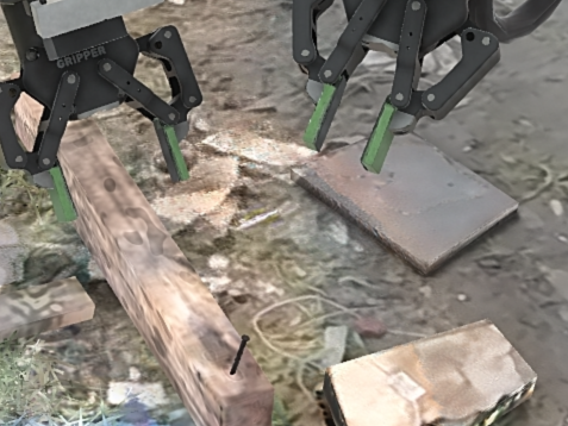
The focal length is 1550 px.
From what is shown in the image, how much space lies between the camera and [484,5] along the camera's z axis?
1042mm

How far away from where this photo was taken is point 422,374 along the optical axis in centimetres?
103.5

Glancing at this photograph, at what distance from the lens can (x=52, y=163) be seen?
3.406ft

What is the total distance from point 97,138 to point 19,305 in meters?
0.154

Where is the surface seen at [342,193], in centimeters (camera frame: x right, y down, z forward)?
(4.5, -1.5, 120.2)

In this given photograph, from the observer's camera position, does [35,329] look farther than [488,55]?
Yes

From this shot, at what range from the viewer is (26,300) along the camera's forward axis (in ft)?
3.499

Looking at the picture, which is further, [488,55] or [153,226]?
[153,226]

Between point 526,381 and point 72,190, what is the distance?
35.7cm

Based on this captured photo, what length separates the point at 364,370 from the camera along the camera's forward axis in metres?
1.033

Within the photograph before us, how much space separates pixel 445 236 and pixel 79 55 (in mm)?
311

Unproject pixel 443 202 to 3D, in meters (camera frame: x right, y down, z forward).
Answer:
(0.123, -0.008, 1.196)

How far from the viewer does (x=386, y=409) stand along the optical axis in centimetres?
100.9

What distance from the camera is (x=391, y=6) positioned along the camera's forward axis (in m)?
0.960

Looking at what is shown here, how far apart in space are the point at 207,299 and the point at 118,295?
10.1 cm

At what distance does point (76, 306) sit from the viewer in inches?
42.24
